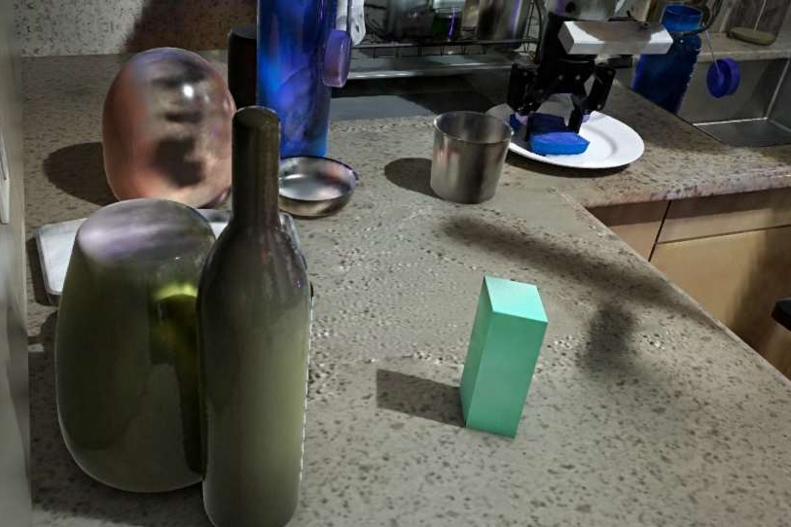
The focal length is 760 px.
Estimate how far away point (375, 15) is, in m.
1.225
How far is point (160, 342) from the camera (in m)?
0.465
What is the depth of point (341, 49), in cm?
80.1
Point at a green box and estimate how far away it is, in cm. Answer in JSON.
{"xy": [495, 351], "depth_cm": 55.5}
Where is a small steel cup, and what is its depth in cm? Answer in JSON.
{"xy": [471, 180], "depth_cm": 88.7}
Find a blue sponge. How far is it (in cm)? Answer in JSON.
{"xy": [554, 141], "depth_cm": 101.9}
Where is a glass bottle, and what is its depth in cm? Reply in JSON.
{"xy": [265, 438], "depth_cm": 44.7}
